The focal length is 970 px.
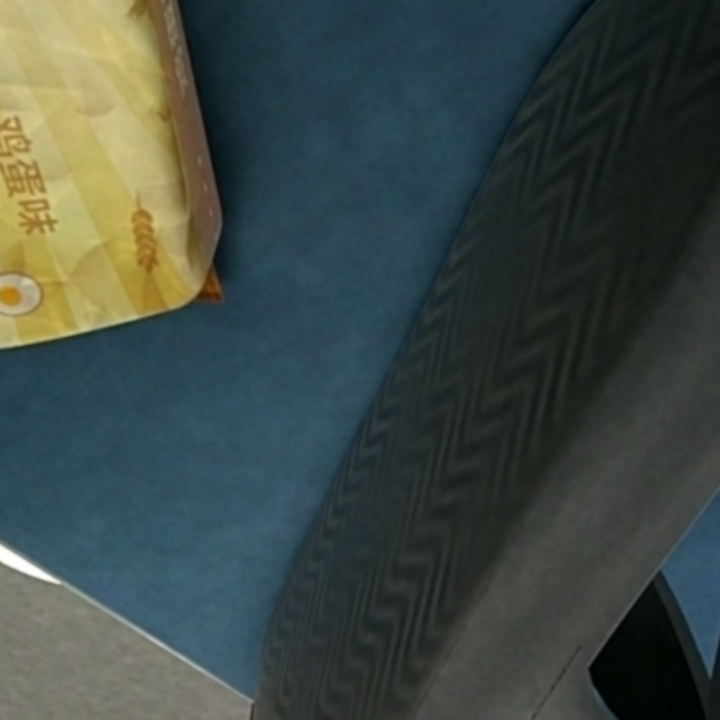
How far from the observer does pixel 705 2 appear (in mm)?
142

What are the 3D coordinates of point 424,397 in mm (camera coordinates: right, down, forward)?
(13, 8, 208)

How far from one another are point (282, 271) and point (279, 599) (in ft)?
0.370

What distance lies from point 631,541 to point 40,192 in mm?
117

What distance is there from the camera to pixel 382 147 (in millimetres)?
205

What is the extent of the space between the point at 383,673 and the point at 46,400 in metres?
0.119

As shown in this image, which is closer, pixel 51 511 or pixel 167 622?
pixel 51 511

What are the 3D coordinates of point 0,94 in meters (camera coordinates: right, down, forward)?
(-0.062, -0.046, 0.161)

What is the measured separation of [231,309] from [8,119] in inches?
3.20

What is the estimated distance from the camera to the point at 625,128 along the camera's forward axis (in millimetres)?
151

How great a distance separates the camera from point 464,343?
7.55 inches

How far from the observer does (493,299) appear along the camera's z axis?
18.2 cm

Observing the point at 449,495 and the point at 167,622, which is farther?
the point at 167,622

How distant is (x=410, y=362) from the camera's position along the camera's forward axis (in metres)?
0.224

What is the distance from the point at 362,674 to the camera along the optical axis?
0.202 metres

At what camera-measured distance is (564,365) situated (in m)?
0.148

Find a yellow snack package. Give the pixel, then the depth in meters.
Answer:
[49,188], 0.173 meters

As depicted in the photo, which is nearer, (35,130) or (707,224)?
(707,224)
